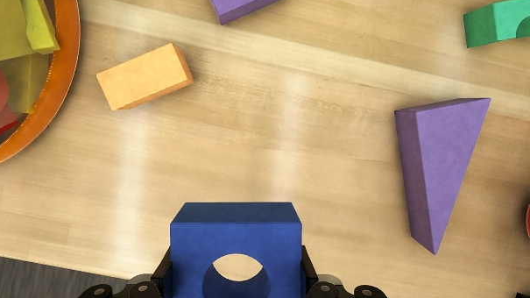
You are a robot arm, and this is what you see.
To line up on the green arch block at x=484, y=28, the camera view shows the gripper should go up.
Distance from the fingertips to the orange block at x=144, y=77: one hundred sixty-eight millimetres.
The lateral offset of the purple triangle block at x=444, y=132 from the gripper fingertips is one hundred ninety-five millimetres right.
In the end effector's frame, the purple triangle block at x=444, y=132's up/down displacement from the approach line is seventy-four millimetres up.
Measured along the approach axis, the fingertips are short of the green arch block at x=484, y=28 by ninety-seven millimetres.
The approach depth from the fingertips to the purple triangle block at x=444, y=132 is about eighty-three millimetres.
